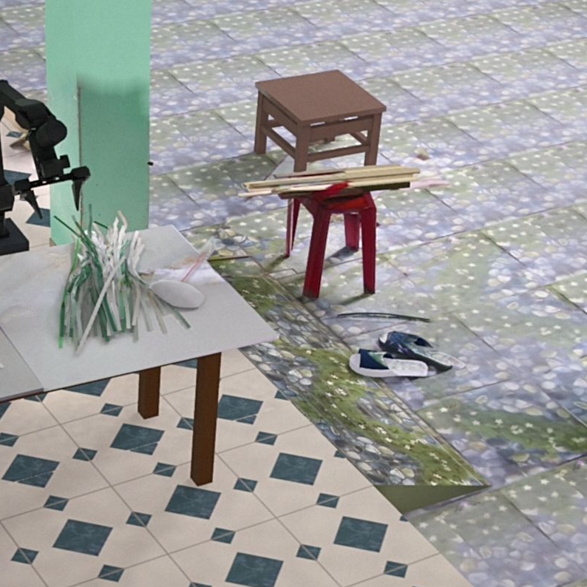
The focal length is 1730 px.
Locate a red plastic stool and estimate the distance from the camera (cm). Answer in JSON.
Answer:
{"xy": [357, 216], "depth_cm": 583.4}

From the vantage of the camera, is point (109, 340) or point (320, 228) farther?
point (320, 228)

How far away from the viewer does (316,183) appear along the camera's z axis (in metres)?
5.578

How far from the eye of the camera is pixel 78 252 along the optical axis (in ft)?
14.785

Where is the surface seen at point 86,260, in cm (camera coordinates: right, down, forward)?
(-53.3, -8.5, 445.1)

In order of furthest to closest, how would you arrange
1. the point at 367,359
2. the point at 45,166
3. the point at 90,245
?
the point at 367,359, the point at 90,245, the point at 45,166

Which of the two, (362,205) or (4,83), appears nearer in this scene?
(4,83)

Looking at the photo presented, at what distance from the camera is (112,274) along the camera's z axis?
434.2 centimetres

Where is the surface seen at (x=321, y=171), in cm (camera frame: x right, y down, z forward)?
(9.1, -39.9, 566.1)

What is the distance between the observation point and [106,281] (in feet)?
14.165

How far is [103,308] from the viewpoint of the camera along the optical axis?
4.249m

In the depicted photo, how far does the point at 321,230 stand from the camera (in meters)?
5.474

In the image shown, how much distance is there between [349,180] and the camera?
5.613 meters

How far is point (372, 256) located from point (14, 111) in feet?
5.435

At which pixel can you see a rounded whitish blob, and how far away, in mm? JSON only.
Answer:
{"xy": [172, 288], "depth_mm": 4339}

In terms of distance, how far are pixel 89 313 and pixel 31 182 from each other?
35.3 centimetres

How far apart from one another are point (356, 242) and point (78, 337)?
1902 mm

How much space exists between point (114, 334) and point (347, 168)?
5.648 feet

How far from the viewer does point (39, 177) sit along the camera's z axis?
416.5 centimetres

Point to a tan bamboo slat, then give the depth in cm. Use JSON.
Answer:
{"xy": [297, 182], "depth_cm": 556.1}
